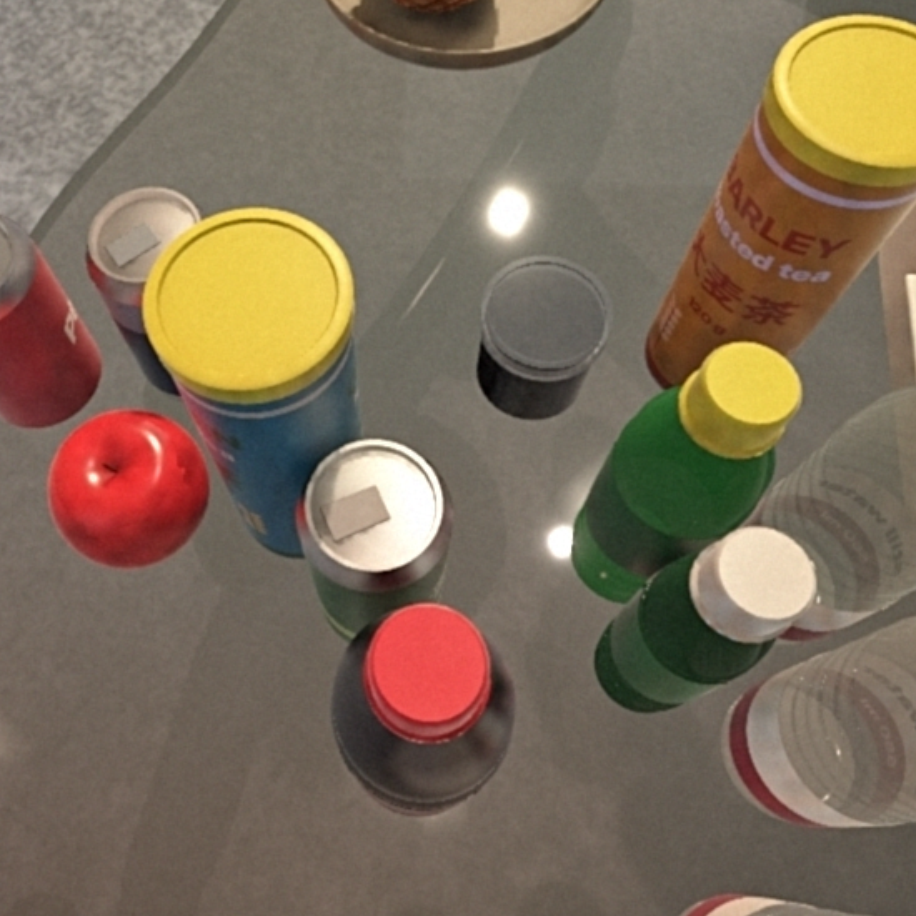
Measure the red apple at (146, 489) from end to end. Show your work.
Physical size ≈ 7.2 cm
Edges: (48, 489), (209, 489)
Size in pixels = 209 − 48 = 161 px
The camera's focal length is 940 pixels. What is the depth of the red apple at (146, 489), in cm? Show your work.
Distance from the camera = focal length × physical size / size in pixels = 940 × 7.2 / 161 = 42.0 cm
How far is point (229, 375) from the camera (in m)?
0.287
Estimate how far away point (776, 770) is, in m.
0.349
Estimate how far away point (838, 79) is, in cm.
32.3
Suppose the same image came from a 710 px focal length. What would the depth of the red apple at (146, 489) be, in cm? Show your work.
Distance from the camera = focal length × physical size / size in pixels = 710 × 7.2 / 161 = 31.8 cm
